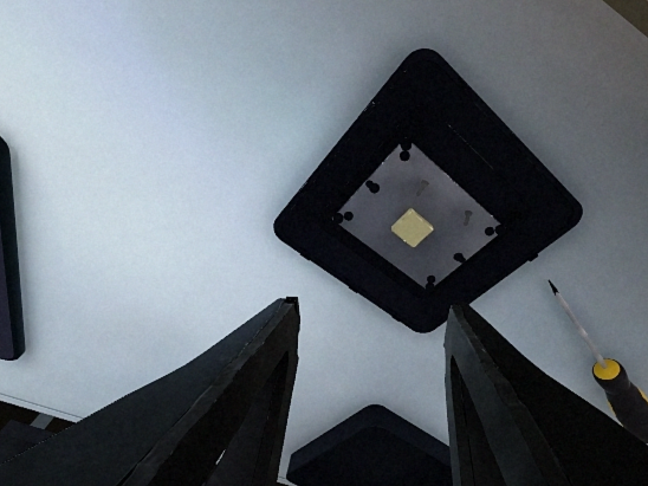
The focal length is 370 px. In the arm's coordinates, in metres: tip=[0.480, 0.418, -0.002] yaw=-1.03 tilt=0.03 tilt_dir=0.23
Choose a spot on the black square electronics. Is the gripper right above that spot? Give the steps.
Black square electronics: at (442, 117)
Where the gripper would land: (379, 193)
Error right in the picture ≈ 0.026 m
Error up in the picture ≈ 0.033 m
Picture right, in the arm's axes = (cos(yaw), sin(yaw)) = (cos(-1.03), sin(-1.03)) = (0.515, -0.857)
Picture up, in the arm's axes = (-sin(yaw), cos(yaw)) = (0.857, 0.515)
Move = error right × picture right + error up × picture up = 0.026 × (0.515, -0.857) + 0.033 × (0.857, 0.515) = (0.042, -0.005) m
Goal = tip + move = (0.480, 0.418) + (0.042, -0.005) = (0.522, 0.413) m
Distance to move = √(0.042² + (-0.005)²) = 0.042 m
Lined up (within 0.02 m)? 0.042 ≥ 0.02, so no
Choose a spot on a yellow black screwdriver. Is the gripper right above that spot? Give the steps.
Yellow black screwdriver: at (646, 419)
Where the gripper would land: (379, 193)
Error right in the picture ≈ 0.170 m
Error up in the picture ≈ -0.140 m
Picture right, in the arm's axes = (cos(yaw), sin(yaw)) = (cos(-1.03), sin(-1.03)) = (0.515, -0.857)
Picture up, in the arm's axes = (-sin(yaw), cos(yaw)) = (0.857, 0.515)
Move = error right × picture right + error up × picture up = 0.170 × (0.515, -0.857) + (-0.140) × (0.857, 0.515) = (-0.032, -0.218) m
Goal = tip + move = (0.480, 0.418) + (-0.032, -0.218) = (0.448, 0.200) m
Distance to move = √((-0.032)² + (-0.218)²) = 0.220 m
Lined up (within 0.02 m)? 0.220 ≥ 0.02, so no
